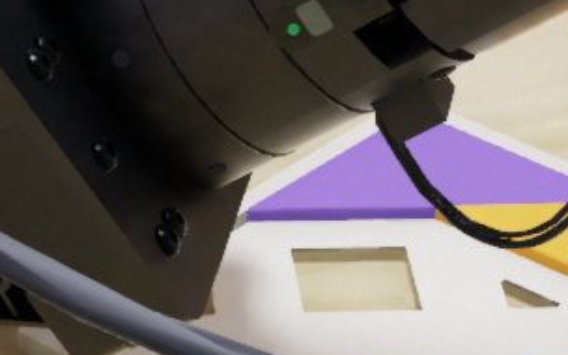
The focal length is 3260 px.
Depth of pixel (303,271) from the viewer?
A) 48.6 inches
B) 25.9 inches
B
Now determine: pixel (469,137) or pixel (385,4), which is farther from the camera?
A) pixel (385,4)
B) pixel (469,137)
B
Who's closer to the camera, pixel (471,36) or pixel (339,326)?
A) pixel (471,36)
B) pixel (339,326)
A
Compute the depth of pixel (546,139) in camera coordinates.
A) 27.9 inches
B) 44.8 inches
A
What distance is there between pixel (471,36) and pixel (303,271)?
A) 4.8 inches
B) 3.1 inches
A
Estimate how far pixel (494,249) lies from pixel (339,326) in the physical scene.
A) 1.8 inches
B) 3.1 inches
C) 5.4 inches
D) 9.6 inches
A
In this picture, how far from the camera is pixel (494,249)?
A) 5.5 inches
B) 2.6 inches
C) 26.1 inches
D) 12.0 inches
C
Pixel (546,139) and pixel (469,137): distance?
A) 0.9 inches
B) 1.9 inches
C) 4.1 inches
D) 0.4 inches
A
